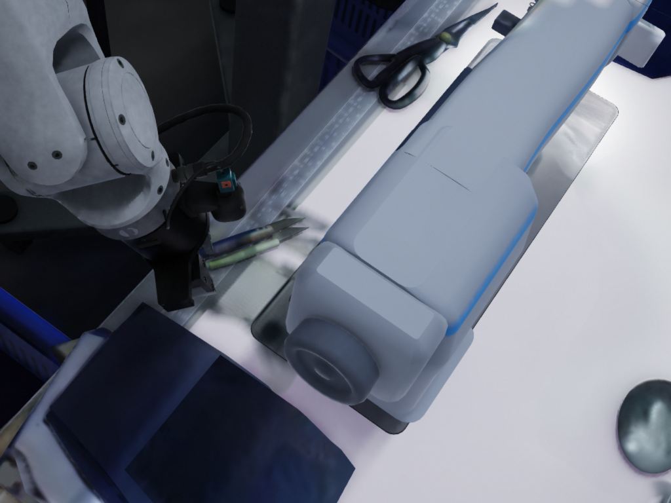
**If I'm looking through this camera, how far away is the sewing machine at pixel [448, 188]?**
67.2cm

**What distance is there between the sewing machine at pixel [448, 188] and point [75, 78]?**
29.5cm

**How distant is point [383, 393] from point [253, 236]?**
26.9cm

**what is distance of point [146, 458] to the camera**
74.5cm

